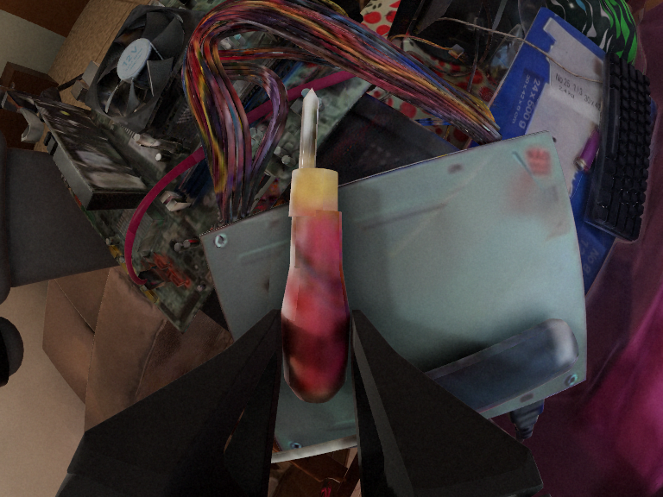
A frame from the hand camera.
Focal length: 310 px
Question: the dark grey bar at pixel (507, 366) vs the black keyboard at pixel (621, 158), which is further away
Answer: the black keyboard

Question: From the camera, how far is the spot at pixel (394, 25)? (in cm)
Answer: 31.8 cm

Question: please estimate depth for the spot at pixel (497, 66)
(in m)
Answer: 0.474 m

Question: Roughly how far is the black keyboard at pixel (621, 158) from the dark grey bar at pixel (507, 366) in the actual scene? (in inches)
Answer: 17.3 in

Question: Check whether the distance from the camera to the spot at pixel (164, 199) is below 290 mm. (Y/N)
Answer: Y

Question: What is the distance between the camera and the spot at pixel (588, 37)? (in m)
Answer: 0.310 m

